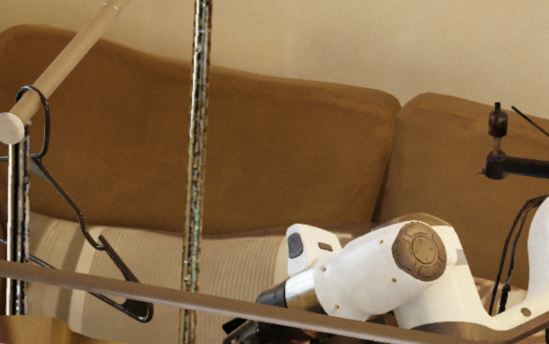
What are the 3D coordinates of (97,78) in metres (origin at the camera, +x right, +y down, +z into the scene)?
(-0.296, -0.156, 5.782)

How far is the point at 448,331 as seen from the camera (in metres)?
3.830

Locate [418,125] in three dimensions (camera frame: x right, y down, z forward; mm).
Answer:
(238, -77, 5741)

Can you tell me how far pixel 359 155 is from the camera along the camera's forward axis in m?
5.739

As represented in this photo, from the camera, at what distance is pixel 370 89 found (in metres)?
5.876

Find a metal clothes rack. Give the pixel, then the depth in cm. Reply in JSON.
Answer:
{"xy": [197, 146], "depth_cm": 468.1}

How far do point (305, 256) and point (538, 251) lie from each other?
29.7cm

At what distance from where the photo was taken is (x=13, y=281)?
4.015 m

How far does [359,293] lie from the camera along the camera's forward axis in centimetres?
379.4

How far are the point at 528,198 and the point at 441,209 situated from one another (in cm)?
15.0

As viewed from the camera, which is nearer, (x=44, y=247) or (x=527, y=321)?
(x=527, y=321)

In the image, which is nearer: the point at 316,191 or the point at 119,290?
the point at 119,290

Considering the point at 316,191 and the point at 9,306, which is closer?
the point at 9,306

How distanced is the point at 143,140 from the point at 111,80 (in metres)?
0.118

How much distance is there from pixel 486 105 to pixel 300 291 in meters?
2.017

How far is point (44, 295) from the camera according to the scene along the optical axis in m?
5.666

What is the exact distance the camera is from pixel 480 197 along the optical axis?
5.687 m

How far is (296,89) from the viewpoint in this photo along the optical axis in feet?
19.009
